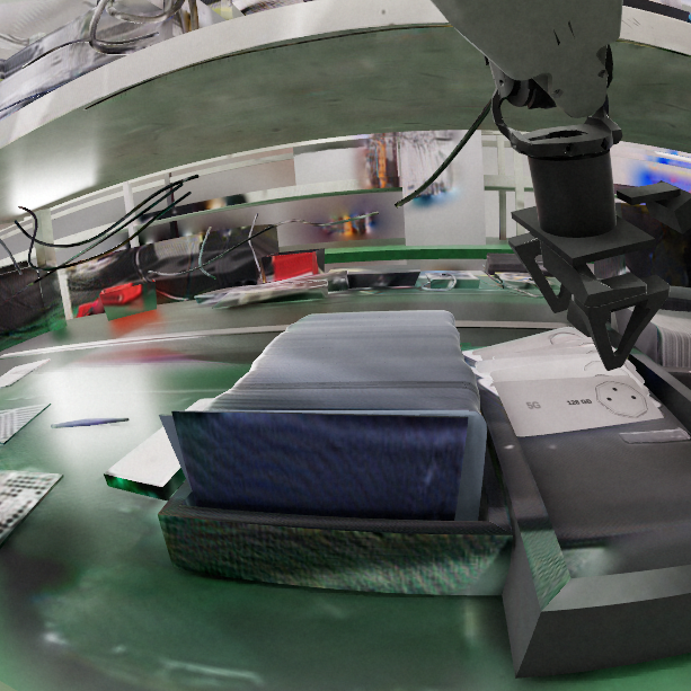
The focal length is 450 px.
Point <131, 297> from point <545, 551>, distance (centimetres)? A rough figure will do. Format: JSON -> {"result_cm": 139}
Hey, which is nearer the camera, point <131, 297> or point <565, 445>? Format: JSON -> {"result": "point <565, 445>"}
Measure the dark grey tray near <629, 582> to point <166, 32>, straight line. [centimetres] A rough figure will do. Format: JSON -> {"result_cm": 83}
Estimate the distance that separates point <622, 599> and point <87, 292>. [centimetres] A rough figure will do. Format: JSON -> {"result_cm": 176}
Give an estimate of the distance between point <565, 445> and point <15, 131>. [centimetres] A rough figure will do. Format: JSON -> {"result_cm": 82}
What's the camera depth reading for the dark grey tray near <629, 582> (centimetres)? A rough figure will do. Format: JSON -> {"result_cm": 16}
